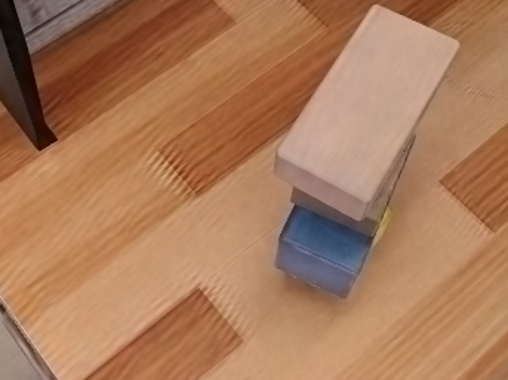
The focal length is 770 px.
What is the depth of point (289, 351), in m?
0.300
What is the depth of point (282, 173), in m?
0.218
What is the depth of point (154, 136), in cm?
35.0
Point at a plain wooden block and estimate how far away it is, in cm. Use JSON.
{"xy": [388, 53], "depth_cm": 22.6}
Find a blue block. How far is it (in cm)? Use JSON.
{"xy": [335, 252], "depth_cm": 25.8}
